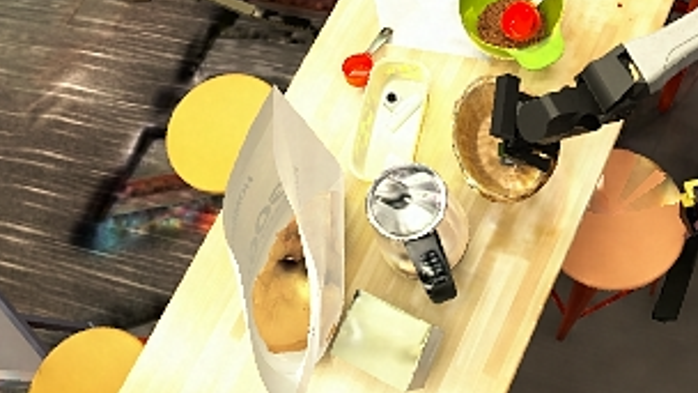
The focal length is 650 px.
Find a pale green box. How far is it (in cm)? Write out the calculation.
Position in the image: (375, 345)
Endpoints: (372, 376), (403, 310)
Apparent span = sqrt((403 - 372)**2 + (376 - 310)**2) = 73 px
Physical span ~ 10.1 cm
Depth = focal length * physical span / apparent span = 650 * 10.1 / 73 = 89.9 cm
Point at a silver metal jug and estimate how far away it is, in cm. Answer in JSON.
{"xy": [405, 221], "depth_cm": 89.6}
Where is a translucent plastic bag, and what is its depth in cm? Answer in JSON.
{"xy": [281, 290], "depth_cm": 103.1}
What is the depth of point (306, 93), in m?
1.233
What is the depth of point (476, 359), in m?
1.041
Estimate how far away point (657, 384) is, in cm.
187.7
